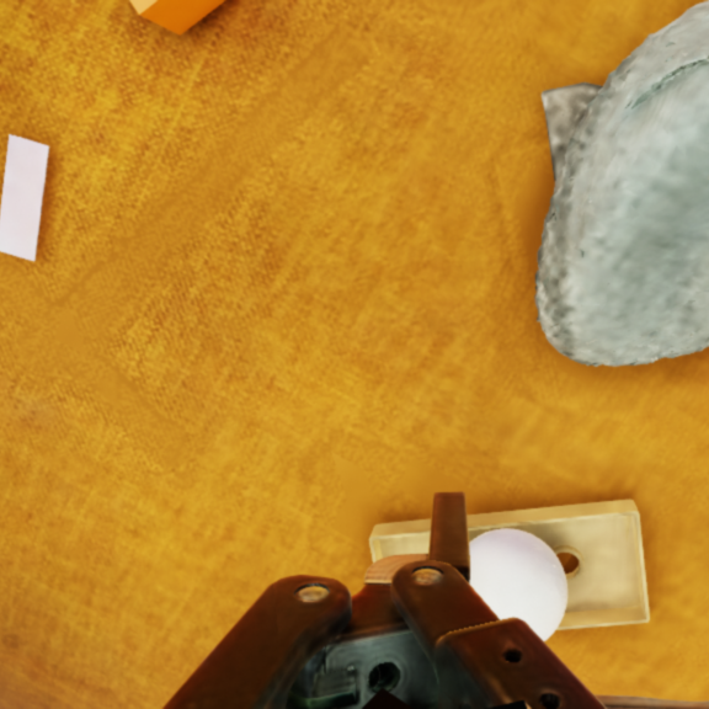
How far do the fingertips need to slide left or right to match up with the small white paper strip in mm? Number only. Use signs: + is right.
-167
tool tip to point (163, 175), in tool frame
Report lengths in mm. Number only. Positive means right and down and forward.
-122, -85, +71
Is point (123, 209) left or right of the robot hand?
left
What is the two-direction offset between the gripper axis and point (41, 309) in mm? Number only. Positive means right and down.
-168, -41
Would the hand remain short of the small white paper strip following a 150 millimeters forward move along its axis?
No
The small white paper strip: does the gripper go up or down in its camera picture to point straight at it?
up
